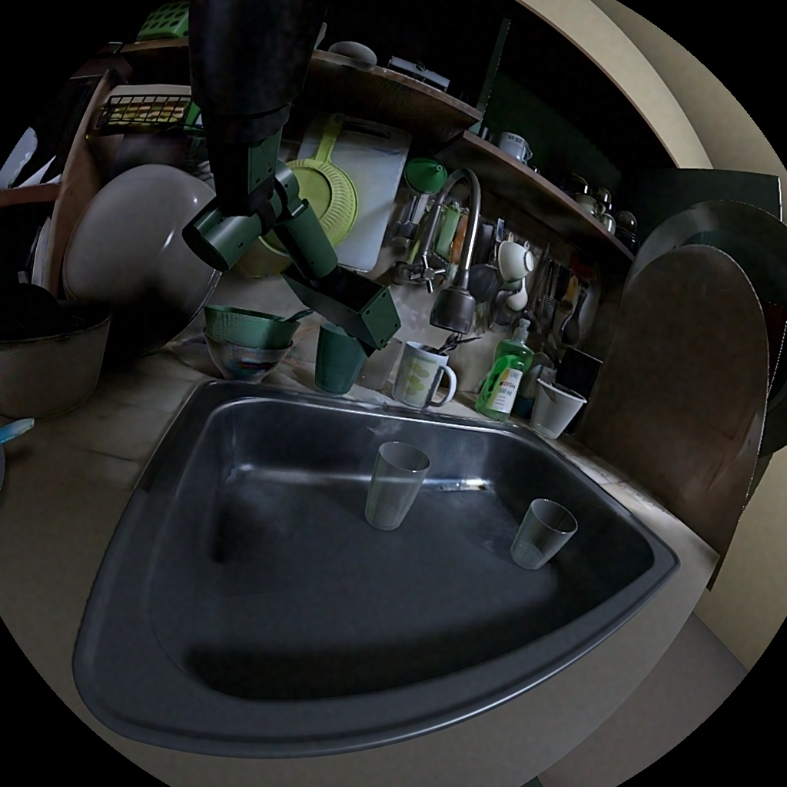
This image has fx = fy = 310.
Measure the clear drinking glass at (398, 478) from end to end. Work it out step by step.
Physical size ~ 12.3 cm
Edge pixels: (386, 530), (407, 444)
Size in pixels = sqrt((407 - 386)**2 + (530 - 444)**2) = 89 px
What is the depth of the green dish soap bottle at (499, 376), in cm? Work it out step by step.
Physical size ~ 6.6 cm
Edge pixels: (489, 373), (519, 384)
Size in pixels = sqrt((519 - 489)**2 + (384 - 373)**2) = 32 px
Distance from the camera = focal length * physical size / size in pixels = 310 * 6.6 / 32 = 63.9 cm
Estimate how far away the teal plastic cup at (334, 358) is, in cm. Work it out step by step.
Physical size ~ 7.3 cm
Edge pixels: (315, 356), (362, 363)
Size in pixels = sqrt((362 - 315)**2 + (363 - 356)**2) = 48 px
Distance from the camera = focal length * physical size / size in pixels = 310 * 7.3 / 48 = 47.1 cm
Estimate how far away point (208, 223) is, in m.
0.166
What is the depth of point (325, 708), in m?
0.095
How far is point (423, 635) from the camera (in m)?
0.257
